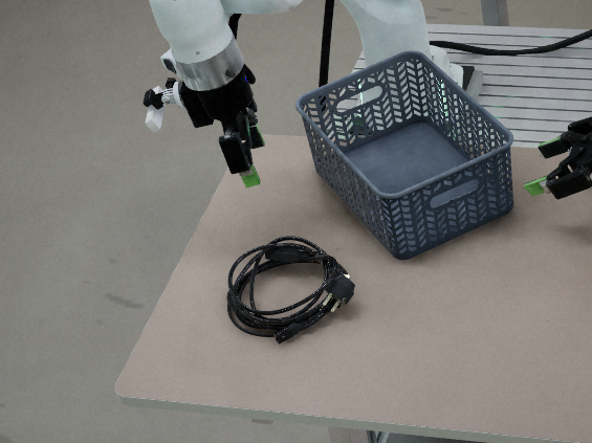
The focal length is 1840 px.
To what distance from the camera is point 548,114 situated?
3.117 meters

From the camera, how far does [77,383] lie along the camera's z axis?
12.845 feet

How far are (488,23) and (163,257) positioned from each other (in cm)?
94.7

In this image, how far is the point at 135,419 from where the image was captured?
149.62 inches

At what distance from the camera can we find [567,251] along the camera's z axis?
8.557ft

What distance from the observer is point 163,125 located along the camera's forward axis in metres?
4.607

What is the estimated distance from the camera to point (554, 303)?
2530mm

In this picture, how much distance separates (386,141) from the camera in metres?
2.877

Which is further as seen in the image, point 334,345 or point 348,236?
point 348,236

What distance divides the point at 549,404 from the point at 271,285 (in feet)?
1.572

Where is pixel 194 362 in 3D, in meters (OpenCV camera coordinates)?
(-0.141, 0.196, 2.558)

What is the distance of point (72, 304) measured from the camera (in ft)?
13.526

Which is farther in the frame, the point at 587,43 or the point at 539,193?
the point at 587,43

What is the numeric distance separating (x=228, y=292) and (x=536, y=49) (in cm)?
90.6

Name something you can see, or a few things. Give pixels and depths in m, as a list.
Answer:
- blue-grey plastic basket (452, 199): 2.739 m
- black power cable (332, 287): 2.557 m

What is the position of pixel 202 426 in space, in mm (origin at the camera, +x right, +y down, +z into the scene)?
(-190, 418, 3751)

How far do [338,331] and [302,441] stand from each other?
3.773 feet
